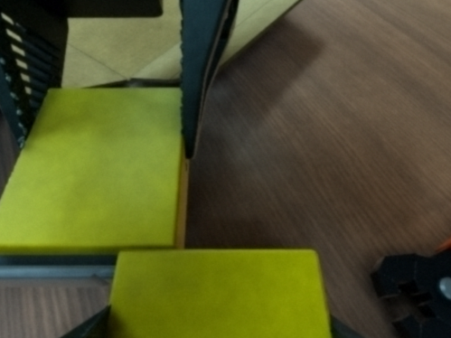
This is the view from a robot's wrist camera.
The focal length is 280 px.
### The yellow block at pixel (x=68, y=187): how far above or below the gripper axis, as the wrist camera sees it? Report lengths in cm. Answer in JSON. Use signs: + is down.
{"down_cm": -3.9}

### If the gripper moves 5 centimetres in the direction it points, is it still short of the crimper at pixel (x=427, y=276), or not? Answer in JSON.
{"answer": false}

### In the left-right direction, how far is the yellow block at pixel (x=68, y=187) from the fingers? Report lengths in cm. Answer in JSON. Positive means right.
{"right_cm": -5.2}

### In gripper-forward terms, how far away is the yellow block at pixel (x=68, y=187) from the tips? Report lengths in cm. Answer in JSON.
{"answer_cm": 2.1}

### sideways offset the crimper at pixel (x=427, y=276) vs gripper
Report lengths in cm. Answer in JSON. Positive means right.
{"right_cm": 8.8}

